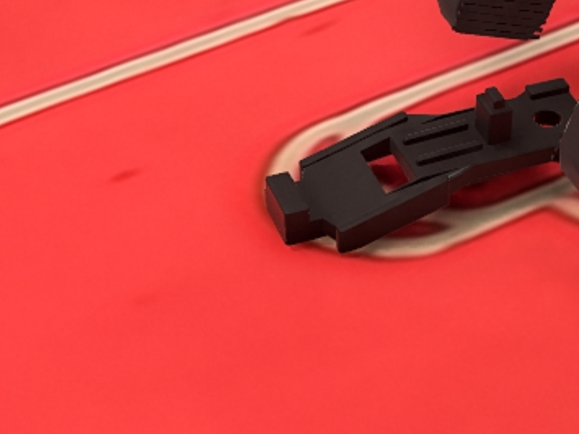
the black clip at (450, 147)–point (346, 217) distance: 2.0 cm
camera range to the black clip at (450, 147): 26.1 cm
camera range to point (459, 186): 25.8 cm
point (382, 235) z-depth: 25.7 cm
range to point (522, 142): 26.2 cm
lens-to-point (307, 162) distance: 26.7 cm
